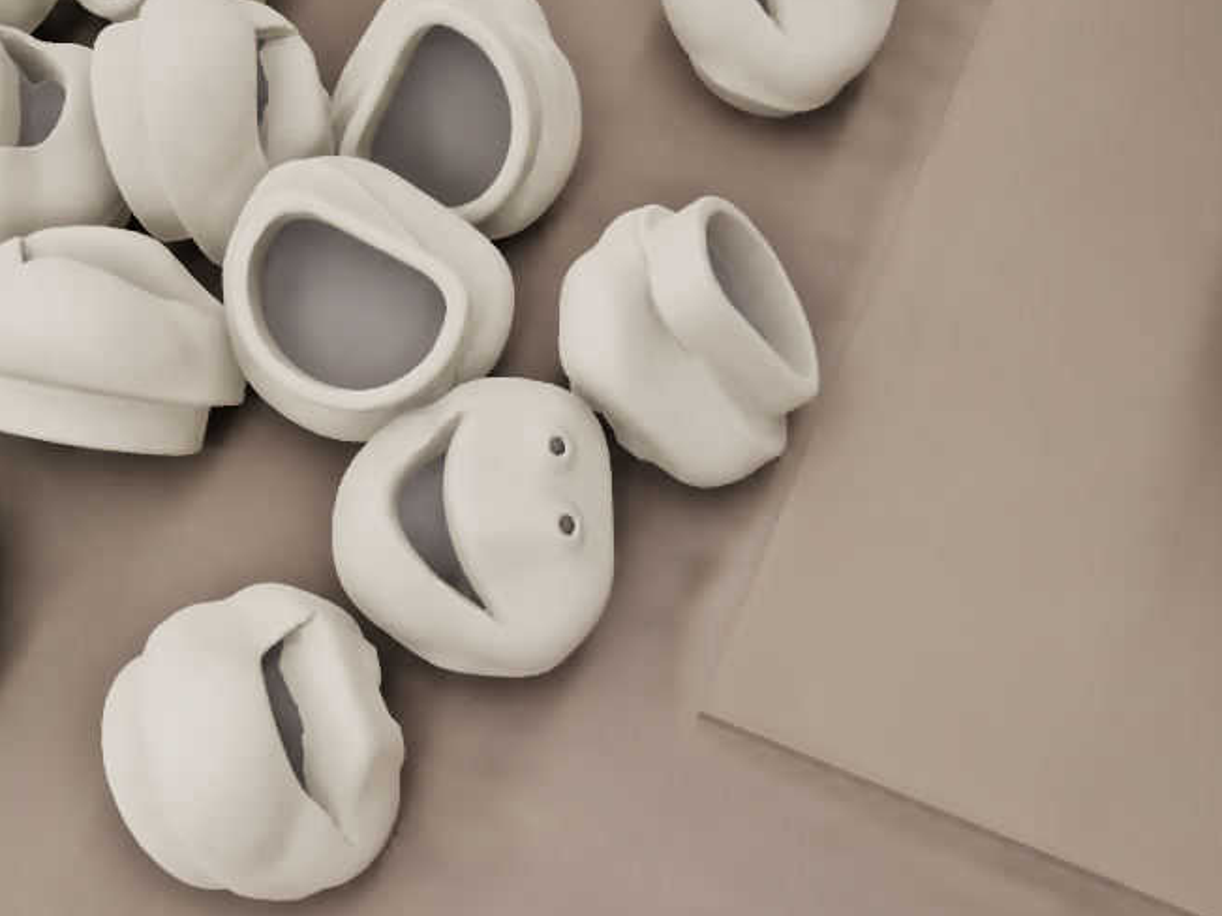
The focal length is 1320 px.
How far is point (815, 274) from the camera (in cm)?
13.7
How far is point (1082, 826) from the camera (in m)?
0.116
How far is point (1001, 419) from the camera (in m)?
0.129
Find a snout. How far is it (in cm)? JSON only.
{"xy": [68, 325], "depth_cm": 10.9}
